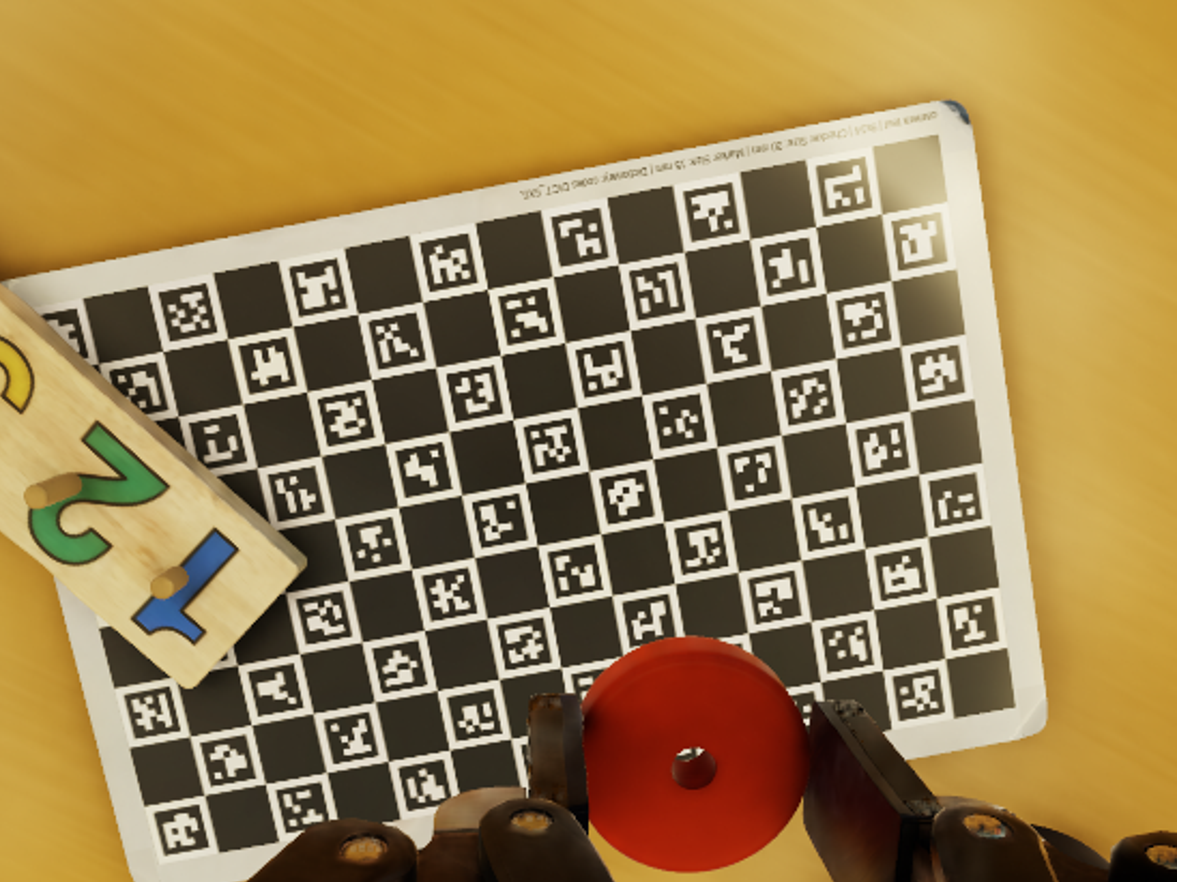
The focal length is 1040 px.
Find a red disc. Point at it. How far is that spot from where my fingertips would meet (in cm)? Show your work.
Where the fingertips would meet: at (688, 752), depth ≈ 16.6 cm
Red disc: at (699, 795), depth ≈ 16.1 cm
Ahead = object depth − fingertip depth = 16.1 − 16.6 = -0.5 cm
Right of the fingertips ≈ 0.1 cm
Down from the fingertips ≈ 0.5 cm
Straight-line distance = √(ahead² + right² + down²) = √((-0.5)² + 0.1² + 0.5²) = 0.7 cm
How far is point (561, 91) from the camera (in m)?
0.311
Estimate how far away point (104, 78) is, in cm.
30.7
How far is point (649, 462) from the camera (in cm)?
32.1
